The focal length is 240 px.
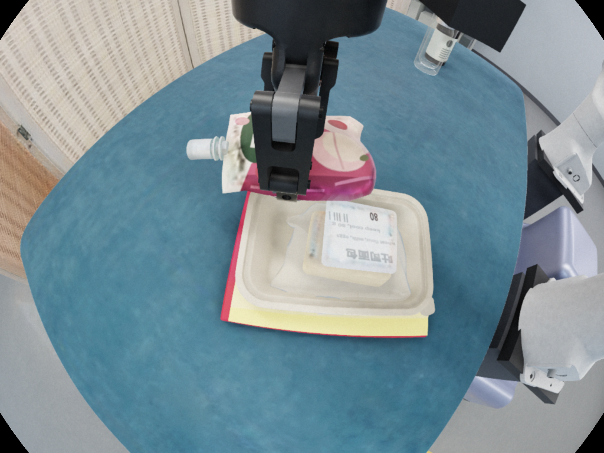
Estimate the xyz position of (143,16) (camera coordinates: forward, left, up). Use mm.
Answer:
(334, 372, 492)

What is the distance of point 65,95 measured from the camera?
10.27 inches

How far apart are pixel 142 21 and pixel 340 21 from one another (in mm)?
622

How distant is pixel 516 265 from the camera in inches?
16.76

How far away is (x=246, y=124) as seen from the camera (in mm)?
195

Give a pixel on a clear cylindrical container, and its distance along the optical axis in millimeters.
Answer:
(437, 52), 400 millimeters

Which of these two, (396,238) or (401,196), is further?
(401,196)

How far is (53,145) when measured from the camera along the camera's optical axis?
0.922 feet

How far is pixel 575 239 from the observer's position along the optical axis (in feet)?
0.932

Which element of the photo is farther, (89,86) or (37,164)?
(89,86)

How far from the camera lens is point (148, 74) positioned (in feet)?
1.506

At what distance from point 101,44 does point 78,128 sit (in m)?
0.185

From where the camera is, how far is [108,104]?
0.383 metres

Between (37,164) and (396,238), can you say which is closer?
(396,238)

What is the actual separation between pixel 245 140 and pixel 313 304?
0.484 feet

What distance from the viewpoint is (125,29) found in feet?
1.021

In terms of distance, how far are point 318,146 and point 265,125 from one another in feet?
0.259

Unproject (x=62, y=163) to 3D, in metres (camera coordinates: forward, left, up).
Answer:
(0.317, 0.491, 0.130)
